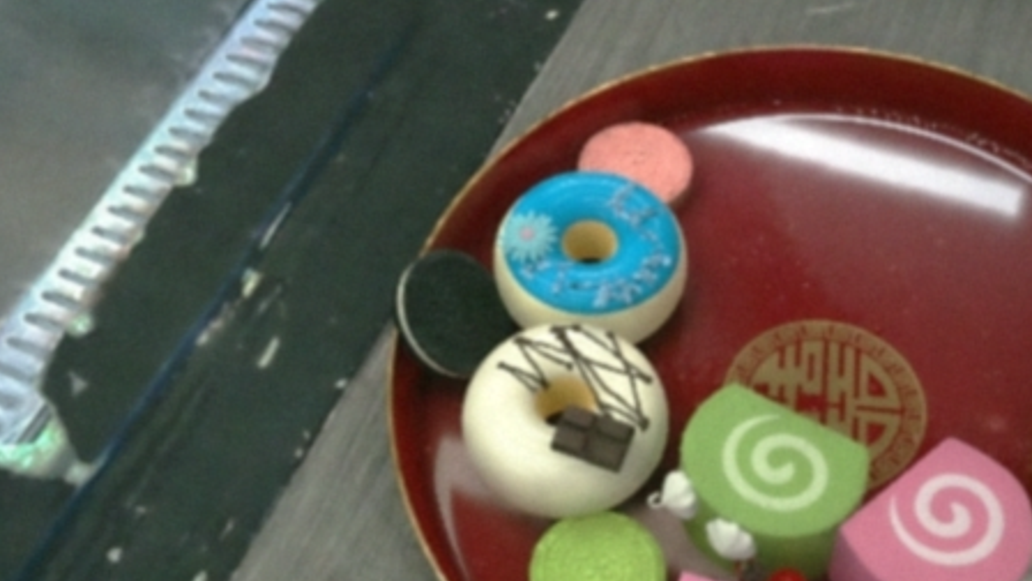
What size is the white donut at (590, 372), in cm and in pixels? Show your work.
Physical size ≈ 6.7 cm
Edges: (463, 420), (667, 420)
Apparent size = 667 − 463 = 204 px
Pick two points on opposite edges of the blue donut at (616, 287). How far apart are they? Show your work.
Physical size ≈ 6.8 cm
Edges: (497, 240), (685, 268)
Apparent size = √((685 − 497)² + (268 − 240)²) = 190 px
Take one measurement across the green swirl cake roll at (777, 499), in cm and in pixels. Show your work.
Physical size ≈ 5.6 cm
Edges: (679, 449), (838, 531)
Apparent size = √((838 − 679)² + (531 − 449)²) = 179 px
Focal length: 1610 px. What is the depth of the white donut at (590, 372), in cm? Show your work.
Distance = focal length × physical size / apparent size = 1610 × 6.7 / 204 = 52.9 cm
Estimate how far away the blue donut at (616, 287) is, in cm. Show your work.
Distance = focal length × physical size / apparent size = 1610 × 6.8 / 190 = 57.6 cm
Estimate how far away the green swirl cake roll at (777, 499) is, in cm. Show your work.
Distance = focal length × physical size / apparent size = 1610 × 5.6 / 179 = 50.4 cm
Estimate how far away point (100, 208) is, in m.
0.628
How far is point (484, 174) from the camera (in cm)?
60.1
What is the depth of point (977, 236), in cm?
61.0
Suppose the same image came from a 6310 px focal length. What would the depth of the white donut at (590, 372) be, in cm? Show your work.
Distance = focal length × physical size / apparent size = 6310 × 6.7 / 204 = 207.2 cm
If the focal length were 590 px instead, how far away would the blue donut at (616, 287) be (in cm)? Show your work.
Distance = focal length × physical size / apparent size = 590 × 6.8 / 190 = 21.1 cm
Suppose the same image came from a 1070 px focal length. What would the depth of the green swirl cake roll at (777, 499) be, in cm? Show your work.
Distance = focal length × physical size / apparent size = 1070 × 5.6 / 179 = 33.5 cm
